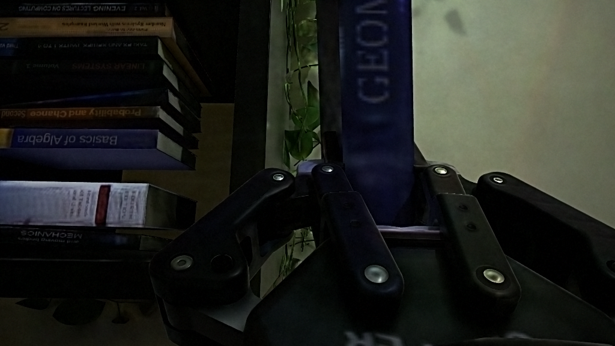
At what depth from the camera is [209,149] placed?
806 mm

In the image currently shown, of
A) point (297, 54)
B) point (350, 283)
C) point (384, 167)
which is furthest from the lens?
point (297, 54)

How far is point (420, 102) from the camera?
0.825m

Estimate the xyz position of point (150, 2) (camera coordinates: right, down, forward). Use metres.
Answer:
(-0.211, -0.229, 0.461)

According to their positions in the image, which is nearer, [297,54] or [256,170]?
[256,170]

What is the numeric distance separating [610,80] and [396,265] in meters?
1.069

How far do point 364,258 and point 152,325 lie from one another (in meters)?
0.802

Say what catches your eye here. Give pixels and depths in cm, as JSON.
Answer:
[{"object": "slim dark book", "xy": [125, 11], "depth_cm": 44.6}, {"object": "thick white book", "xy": [158, 208], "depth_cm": 43.4}, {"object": "green trailing plant", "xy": [298, 145], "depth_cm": 59.2}, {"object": "purple-blue book", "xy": [81, 148], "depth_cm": 41.5}, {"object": "tan book", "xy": [204, 84], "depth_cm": 58.3}]

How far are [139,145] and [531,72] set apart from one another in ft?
2.904

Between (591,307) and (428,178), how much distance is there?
0.057 metres

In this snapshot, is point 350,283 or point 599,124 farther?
point 599,124

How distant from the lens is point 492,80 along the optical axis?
0.835 m

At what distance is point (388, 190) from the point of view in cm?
13.5

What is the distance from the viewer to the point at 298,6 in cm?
87.3

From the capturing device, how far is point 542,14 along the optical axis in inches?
34.12

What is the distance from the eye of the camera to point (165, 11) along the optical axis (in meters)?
0.452

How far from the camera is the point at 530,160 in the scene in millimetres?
799

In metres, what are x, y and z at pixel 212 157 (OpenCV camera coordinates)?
(-0.221, -0.036, 0.803)
